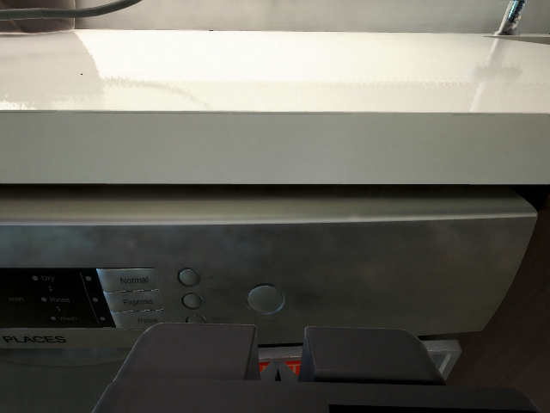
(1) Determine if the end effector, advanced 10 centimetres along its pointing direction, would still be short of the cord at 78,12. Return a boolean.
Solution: true
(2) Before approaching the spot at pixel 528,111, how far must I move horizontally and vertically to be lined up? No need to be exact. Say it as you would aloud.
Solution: right eleven centimetres, then up twelve centimetres
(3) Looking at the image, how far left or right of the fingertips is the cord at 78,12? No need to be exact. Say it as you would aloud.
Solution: left twenty centimetres
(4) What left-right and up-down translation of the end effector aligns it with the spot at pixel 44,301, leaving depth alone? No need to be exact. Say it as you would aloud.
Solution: left thirteen centimetres, then up two centimetres
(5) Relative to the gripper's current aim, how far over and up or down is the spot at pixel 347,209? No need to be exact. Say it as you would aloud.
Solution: right four centimetres, then up seven centimetres
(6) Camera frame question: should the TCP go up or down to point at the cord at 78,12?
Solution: up
